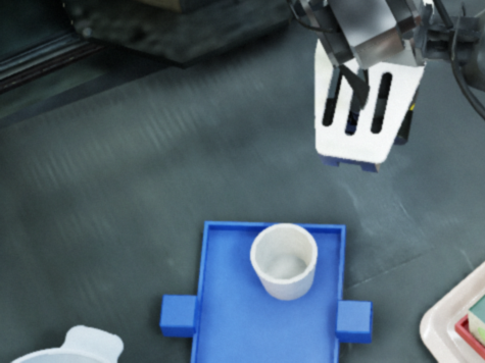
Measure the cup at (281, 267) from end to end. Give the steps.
Actual span ≈ 5.3 cm
Opposite edges: (276, 297), (289, 223)
Span in pixels = sqrt((289 - 276)^2 + (297 - 223)^2) = 75 px
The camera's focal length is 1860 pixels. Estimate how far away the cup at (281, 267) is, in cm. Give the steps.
Distance from the camera = focal length * actual span / span in pixels = 1860 * 5.3 / 75 = 131.4 cm
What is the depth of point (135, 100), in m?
1.382
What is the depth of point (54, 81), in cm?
139.6
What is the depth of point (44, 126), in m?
1.375
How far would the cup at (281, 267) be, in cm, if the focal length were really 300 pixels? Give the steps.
Distance from the camera = focal length * actual span / span in pixels = 300 * 5.3 / 75 = 21.2 cm
